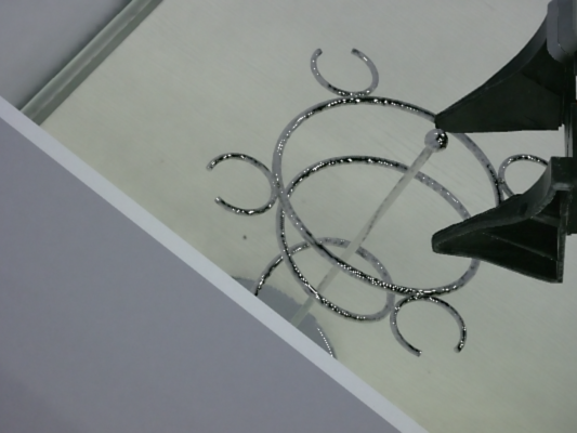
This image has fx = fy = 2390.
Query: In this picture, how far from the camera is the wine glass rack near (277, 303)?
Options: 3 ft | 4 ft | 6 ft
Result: 6 ft
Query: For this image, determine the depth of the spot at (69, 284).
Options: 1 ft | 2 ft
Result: 2 ft
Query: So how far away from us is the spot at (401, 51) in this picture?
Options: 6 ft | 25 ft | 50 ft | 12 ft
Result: 6 ft
